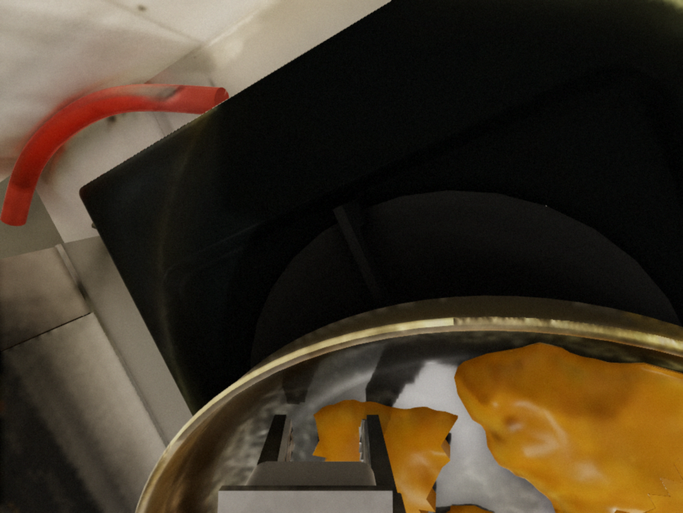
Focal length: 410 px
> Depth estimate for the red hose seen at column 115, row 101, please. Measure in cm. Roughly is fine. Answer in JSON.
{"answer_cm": 27}
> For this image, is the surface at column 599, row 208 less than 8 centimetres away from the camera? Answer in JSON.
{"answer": false}
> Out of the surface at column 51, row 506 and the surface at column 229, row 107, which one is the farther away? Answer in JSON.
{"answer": "surface at column 51, row 506"}
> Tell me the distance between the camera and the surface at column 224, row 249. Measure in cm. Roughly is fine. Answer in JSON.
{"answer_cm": 21}
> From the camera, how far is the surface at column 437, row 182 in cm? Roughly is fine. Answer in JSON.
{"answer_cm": 18}
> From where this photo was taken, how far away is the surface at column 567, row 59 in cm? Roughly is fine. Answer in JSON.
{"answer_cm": 15}
